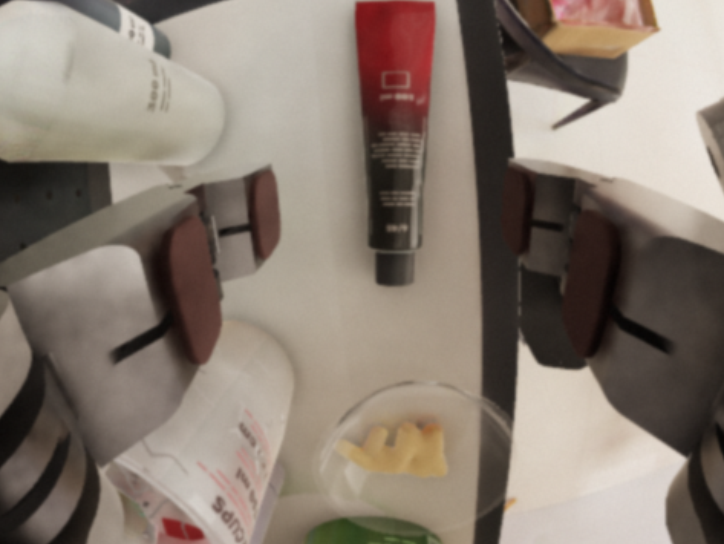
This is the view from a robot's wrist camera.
| viewer distance to the clear shallow dish at [430, 469] | 23.1 centimeters |
| more distant: the open cardboard box at [596, 37] or the spot at pixel [283, 417] | The open cardboard box at [596, 37] |
| the cream pump bottle at [45, 78] range from camera | 7.1 centimeters |
| viewer distance to the spot at pixel [466, 43] | 18.3 centimeters |
